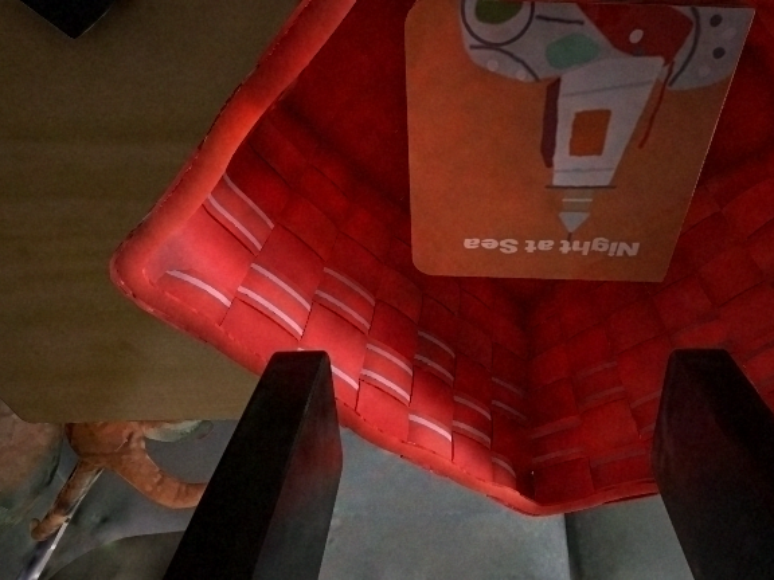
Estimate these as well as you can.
Robot, how far forward along the tool axis is the surface at (556, 142) from your fingertips in cm?
Answer:
6.8 cm forward.
Which ways, and how much each, should the gripper shift so its fingertips land on the surface at (22, 102) in cm?
Answer:
13.8 cm left, 2.1 cm up and 11.5 cm forward to get there.
What is the projected distance from the fingertips to the surface at (325, 235) along the approach direction in cm?
Answer:
8.1 cm ahead.
How far should the hand move laterally to line up with the surface at (556, 142) in cm?
Answer:
1.8 cm right, roughly.
Is the gripper pointing at the surface at (325, 235) tightly enough, meaning within 3.2 cm? True or false?
Answer:
False.
